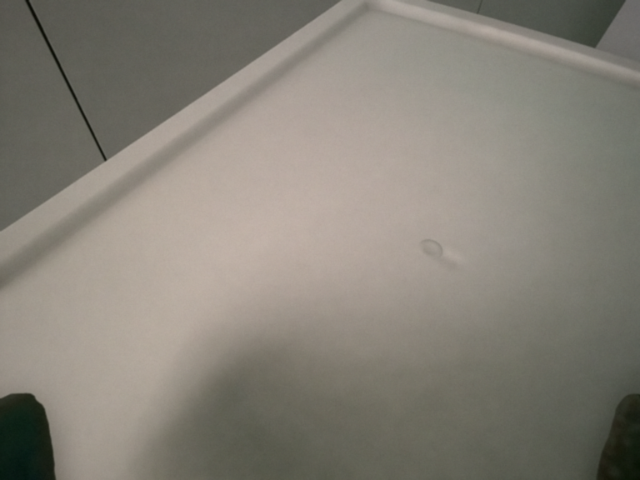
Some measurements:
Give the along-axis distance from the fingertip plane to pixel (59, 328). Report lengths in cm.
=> 3.4 cm
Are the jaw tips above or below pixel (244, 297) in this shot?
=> below
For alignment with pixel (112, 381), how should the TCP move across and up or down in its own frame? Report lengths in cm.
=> 5.5 cm to the left, 1.0 cm down
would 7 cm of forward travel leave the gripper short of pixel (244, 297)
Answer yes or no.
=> no
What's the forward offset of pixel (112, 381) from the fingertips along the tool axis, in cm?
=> 2.2 cm
